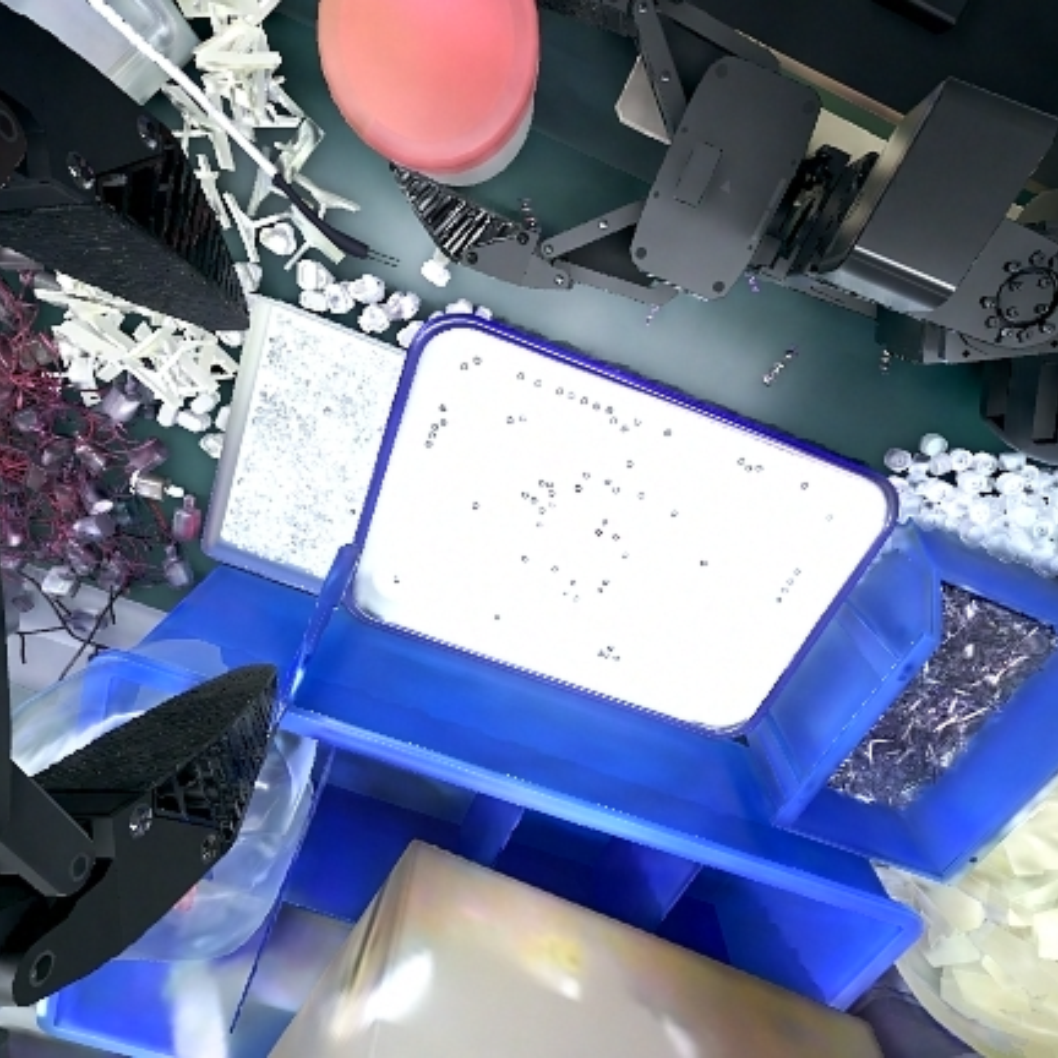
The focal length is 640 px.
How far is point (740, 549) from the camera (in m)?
0.409
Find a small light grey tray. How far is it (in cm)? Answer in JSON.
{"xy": [224, 483], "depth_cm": 39.1}
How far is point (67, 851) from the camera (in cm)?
9.5
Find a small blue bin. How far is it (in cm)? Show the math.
Location: (819, 694)
Edges: (847, 852), (1043, 577)
Apparent span = sqrt((1043 - 847)**2 + (852 - 577)**2) = 338 px
Physical span ~ 20.6 cm
Distance = focal length * physical span / apparent span = 640 * 20.6 / 338 = 39.0 cm
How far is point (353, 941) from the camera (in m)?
0.367
